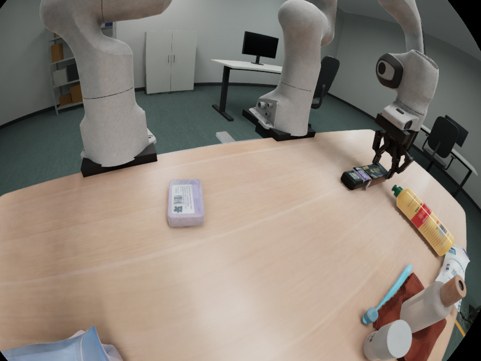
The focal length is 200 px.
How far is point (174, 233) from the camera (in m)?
0.275
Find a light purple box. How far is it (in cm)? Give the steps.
Position in the image: (185, 202)
Edges: (167, 202), (203, 202)
Apparent size = 203 - 167 = 36 px
Actual size ≈ 5.6 cm
Depth = focal length · actual size / apparent size = 200 · 5.6 / 36 = 31.1 cm
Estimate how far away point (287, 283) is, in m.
0.231
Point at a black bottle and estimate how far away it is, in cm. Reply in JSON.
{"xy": [353, 181], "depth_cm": 38.9}
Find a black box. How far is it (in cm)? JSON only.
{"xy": [381, 171], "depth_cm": 42.5}
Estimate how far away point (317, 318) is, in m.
0.190
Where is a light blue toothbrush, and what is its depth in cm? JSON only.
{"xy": [370, 318], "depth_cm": 16.7}
